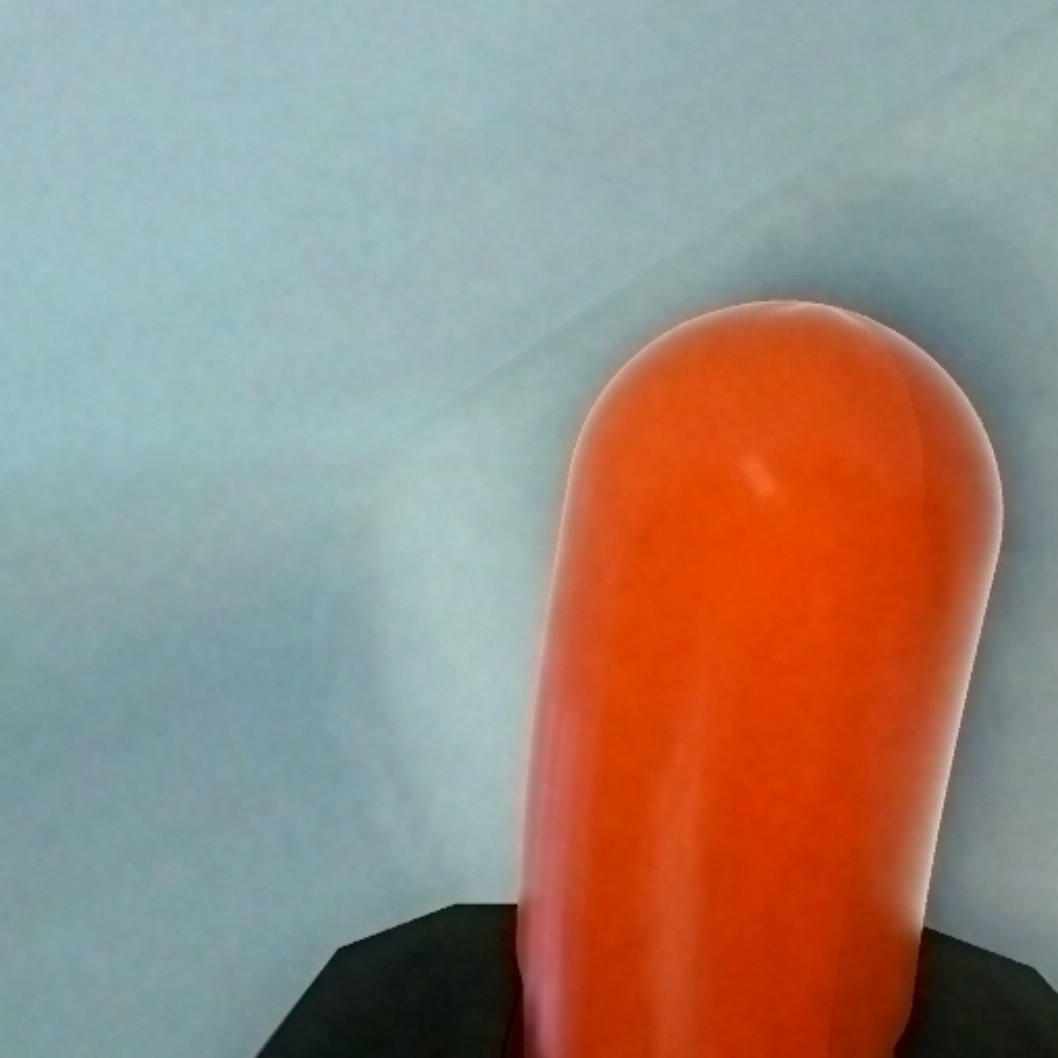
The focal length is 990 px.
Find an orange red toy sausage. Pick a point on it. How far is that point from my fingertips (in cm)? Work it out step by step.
Where the fingertips would meet: at (693, 1040), depth ≈ 7.3 cm
Orange red toy sausage: at (741, 1027), depth ≈ 5.2 cm
Ahead = object depth − fingertip depth = 5.2 − 7.3 = -2.1 cm
Right of the fingertips ≈ 0.2 cm
Down from the fingertips ≈ -1.2 cm
Total distance = √(ahead² + right² + down²) = √((-2.1)² + 0.2² + (-1.2)²) = 2.4 cm
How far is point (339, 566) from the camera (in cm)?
9.6
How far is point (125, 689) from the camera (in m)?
0.080
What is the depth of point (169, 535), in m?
0.077
